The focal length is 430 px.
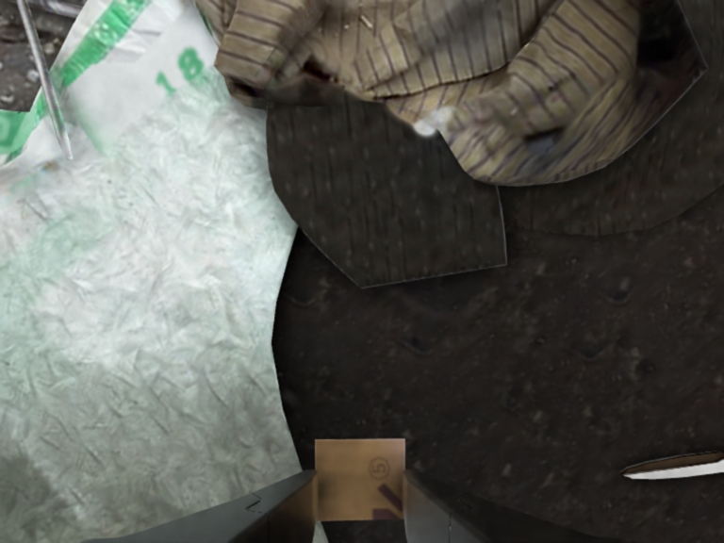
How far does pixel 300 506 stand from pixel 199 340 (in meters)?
0.104

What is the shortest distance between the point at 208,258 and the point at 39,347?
8.6 centimetres

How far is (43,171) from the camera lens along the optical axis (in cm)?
18.2

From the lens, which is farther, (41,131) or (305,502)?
(41,131)

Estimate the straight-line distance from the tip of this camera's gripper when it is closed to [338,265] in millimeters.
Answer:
84

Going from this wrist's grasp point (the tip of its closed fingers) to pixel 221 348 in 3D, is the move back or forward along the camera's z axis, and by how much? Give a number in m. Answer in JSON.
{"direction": "forward", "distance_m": 0.053}

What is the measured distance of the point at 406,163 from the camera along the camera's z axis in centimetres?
17.6

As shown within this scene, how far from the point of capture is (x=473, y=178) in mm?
183

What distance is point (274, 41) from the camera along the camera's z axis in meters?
0.147

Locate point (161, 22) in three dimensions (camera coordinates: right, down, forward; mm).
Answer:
(-80, -99, 172)

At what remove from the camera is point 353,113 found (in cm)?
17.3

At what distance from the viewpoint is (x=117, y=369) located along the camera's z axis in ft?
0.631

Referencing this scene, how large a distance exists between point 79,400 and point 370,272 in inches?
5.58

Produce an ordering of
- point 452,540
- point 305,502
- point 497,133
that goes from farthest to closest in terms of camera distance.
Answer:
point 497,133
point 305,502
point 452,540

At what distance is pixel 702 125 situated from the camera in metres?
0.191

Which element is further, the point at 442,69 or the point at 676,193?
the point at 676,193

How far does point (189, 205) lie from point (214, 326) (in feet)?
0.178

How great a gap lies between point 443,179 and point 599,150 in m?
0.061

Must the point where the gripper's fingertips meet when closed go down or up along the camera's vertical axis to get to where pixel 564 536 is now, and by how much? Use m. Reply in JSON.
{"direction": "up", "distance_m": 0.023}

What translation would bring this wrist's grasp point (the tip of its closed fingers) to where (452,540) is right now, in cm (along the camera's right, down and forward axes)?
(1.7, -1.4, -5.4)

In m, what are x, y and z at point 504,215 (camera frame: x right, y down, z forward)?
(0.066, -0.026, 0.198)

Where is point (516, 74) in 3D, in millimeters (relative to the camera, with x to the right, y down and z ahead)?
(57, -72, 159)

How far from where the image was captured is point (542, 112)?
15.9cm

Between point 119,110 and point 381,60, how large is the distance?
11.1 centimetres

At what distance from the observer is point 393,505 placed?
0.137 metres

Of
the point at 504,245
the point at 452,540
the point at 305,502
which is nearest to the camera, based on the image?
the point at 452,540

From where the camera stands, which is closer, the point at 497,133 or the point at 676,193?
the point at 497,133
